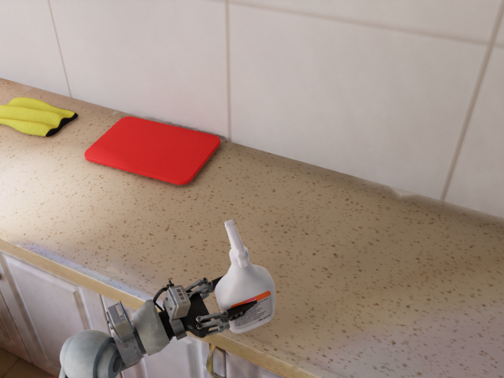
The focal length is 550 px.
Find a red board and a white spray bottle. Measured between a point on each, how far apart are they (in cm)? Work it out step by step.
Red board: pixel (170, 144), depth ≈ 157.2 cm
White spray bottle: pixel (238, 292), depth ≈ 93.3 cm
Difference in the image plane ≈ 38.0 cm
Depth difference = 157.2 - 93.3 = 63.9 cm
Total distance = √(difference in the image plane² + depth difference²) = √(38.0² + 63.9²) = 74.3 cm
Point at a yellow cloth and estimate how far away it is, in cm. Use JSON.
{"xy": [32, 117], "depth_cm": 170.9}
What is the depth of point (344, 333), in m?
1.081
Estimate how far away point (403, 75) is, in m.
1.221
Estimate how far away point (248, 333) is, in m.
1.090
